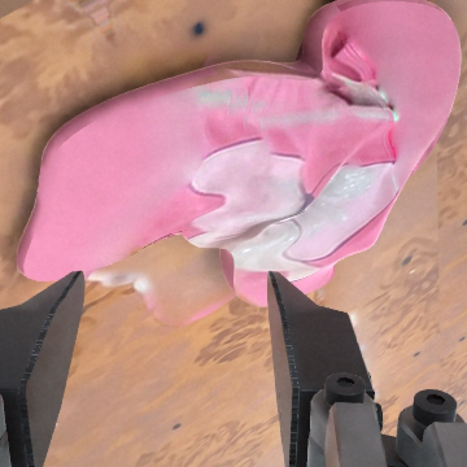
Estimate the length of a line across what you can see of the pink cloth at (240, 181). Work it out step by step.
True span: about 24.6 cm
Opposite edges: (25, 276), (457, 87)
Apparent span = sqrt((457 - 25)^2 + (276 - 87)^2) = 472 px
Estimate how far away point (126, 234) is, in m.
0.374
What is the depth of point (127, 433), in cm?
55.7
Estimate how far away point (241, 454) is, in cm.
68.1
